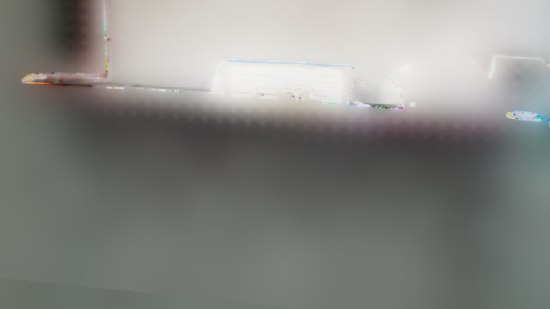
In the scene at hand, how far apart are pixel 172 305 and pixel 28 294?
1.051 feet

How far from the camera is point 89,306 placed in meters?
2.180

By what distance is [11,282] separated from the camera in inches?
86.41

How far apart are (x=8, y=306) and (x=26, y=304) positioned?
42mm

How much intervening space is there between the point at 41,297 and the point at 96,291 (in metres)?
0.125

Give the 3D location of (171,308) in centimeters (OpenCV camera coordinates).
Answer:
(-21.8, 32.5, 214.9)

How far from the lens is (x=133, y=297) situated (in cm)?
215.6

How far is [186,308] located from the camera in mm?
2143

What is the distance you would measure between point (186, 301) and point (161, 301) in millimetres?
54

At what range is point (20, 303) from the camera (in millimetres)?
2206

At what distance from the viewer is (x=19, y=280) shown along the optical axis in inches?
86.21

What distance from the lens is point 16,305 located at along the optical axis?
7.246 ft

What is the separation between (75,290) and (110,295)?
7.8cm

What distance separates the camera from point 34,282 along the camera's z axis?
2185mm

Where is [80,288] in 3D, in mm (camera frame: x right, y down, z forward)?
(-413, 285, 2171)

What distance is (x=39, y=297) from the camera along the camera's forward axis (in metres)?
2.194

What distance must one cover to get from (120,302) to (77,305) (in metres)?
0.097

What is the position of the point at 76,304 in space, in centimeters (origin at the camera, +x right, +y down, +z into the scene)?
(-42.5, 32.1, 218.4)
